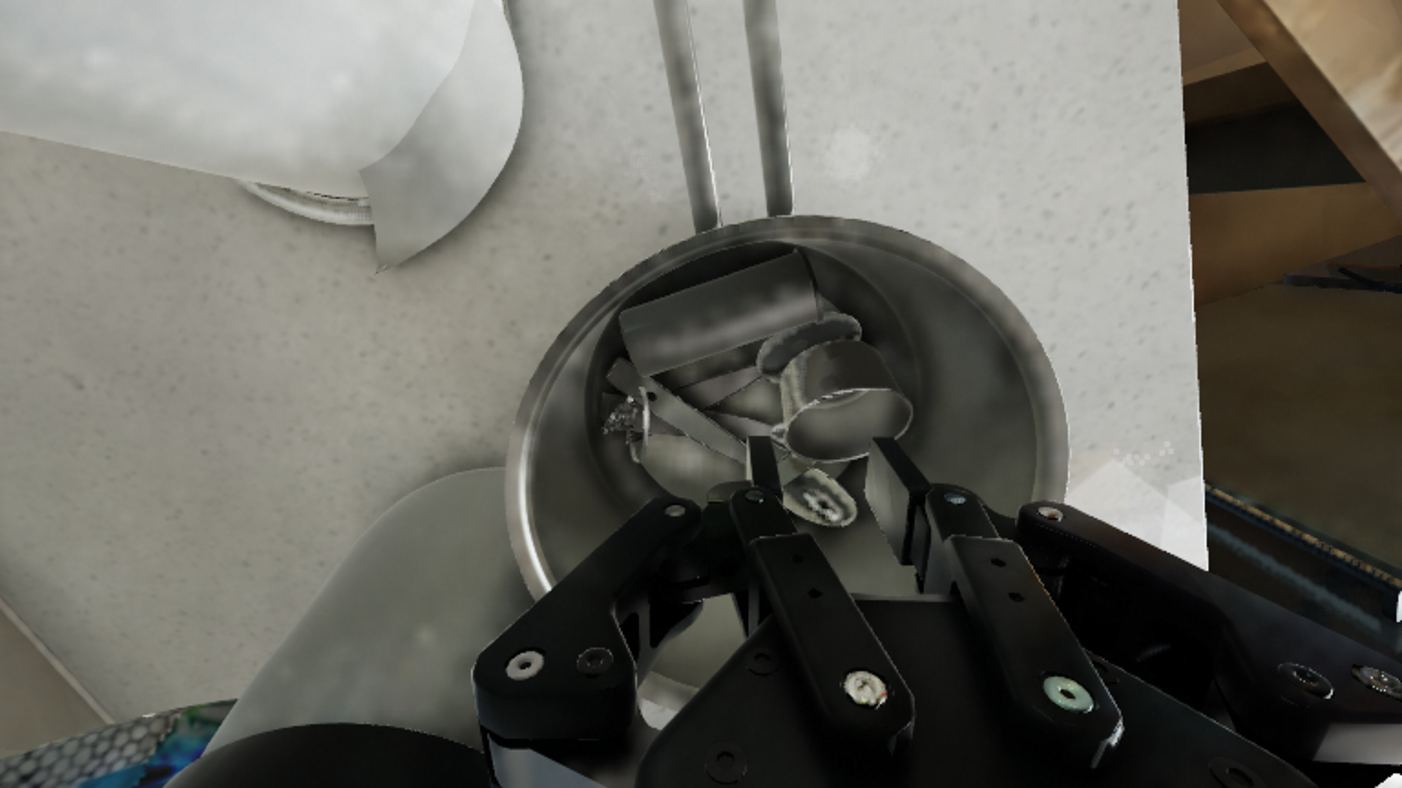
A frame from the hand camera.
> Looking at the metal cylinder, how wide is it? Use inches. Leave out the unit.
1.2
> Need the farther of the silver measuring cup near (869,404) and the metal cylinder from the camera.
silver measuring cup
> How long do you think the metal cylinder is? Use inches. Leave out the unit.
3.2
